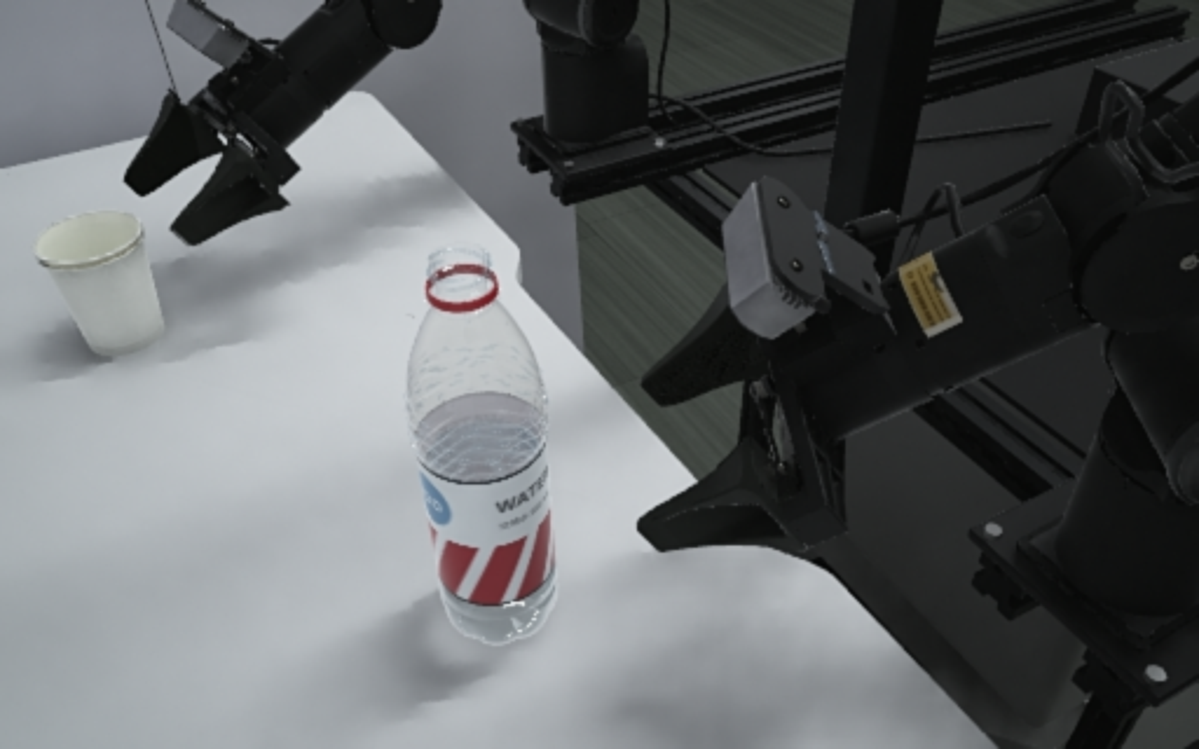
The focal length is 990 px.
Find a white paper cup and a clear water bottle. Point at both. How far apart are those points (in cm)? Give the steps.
White paper cup: pixel (129, 319), depth: about 71.9 cm
Clear water bottle: pixel (462, 464), depth: about 43.8 cm
Offset across the image: about 29.2 cm
Depth offset = 71.9 - 43.8 = 28.1 cm
Distance = sqrt(offset across the image^2 + depth offset^2) = sqrt(29.2^2 + 28.1^2) = 40.5 cm
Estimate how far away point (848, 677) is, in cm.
51.1
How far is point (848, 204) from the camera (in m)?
0.69
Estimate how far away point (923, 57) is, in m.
0.63
